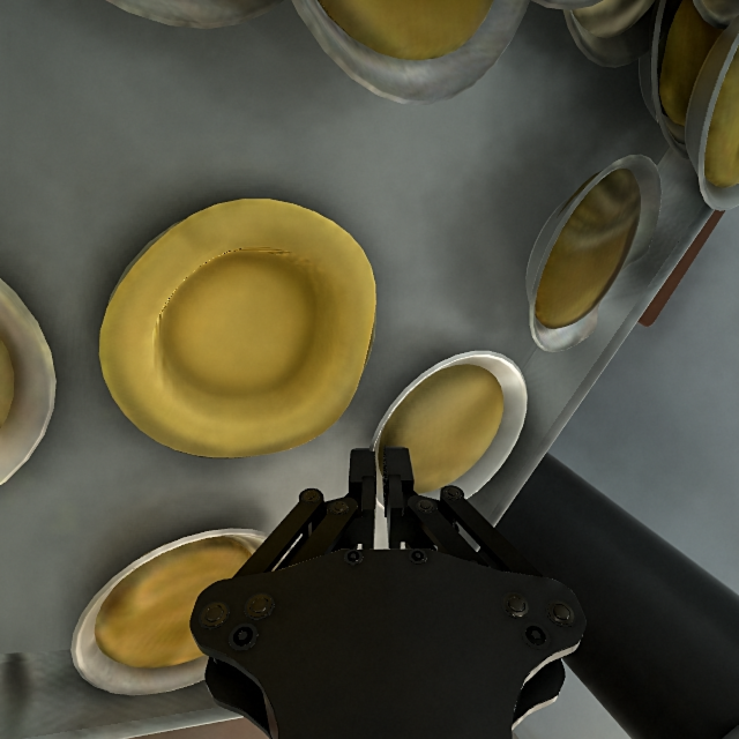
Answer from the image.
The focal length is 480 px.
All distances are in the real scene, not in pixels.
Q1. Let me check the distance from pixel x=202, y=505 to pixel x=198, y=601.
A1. 58 millimetres

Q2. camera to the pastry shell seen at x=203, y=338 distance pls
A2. 138 millimetres

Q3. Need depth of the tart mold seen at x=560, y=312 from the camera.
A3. 184 millimetres

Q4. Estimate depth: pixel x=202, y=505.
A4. 167 millimetres

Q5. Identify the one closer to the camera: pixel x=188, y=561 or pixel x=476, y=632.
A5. pixel x=476, y=632

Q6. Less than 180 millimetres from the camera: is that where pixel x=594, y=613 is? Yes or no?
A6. no

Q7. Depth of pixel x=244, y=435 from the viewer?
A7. 142 millimetres

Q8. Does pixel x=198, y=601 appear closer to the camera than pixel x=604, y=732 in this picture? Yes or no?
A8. yes

